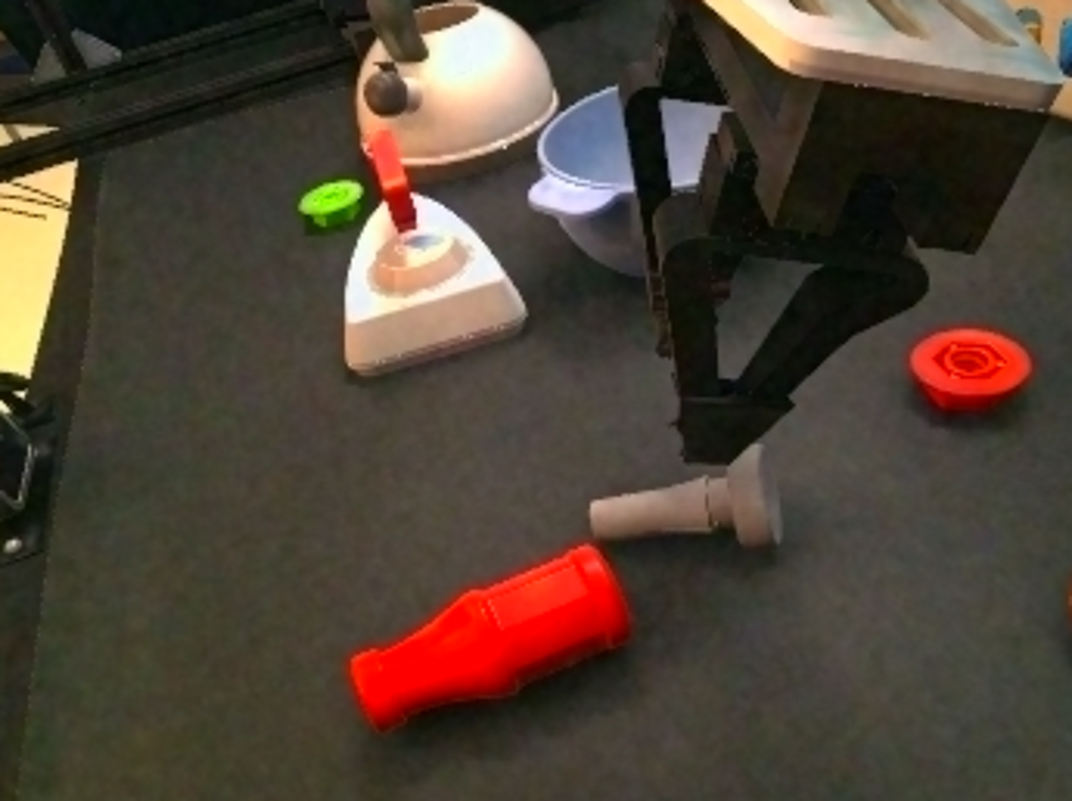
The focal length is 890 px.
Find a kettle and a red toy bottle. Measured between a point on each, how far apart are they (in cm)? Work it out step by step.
Kettle: pixel (492, 85), depth: about 48.9 cm
Red toy bottle: pixel (439, 669), depth: about 23.6 cm
Gap across the image: about 27.1 cm
Depth gap = 48.9 - 23.6 = 25.3 cm
Straight-line distance = sqrt(gap across the image^2 + depth gap^2) = sqrt(27.1^2 + 25.3^2) = 37.1 cm
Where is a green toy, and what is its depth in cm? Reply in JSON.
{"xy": [330, 206], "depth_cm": 48.9}
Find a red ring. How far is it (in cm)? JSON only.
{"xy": [986, 355], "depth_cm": 30.0}
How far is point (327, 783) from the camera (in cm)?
24.4
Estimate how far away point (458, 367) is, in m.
0.38
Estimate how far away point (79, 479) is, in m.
0.37
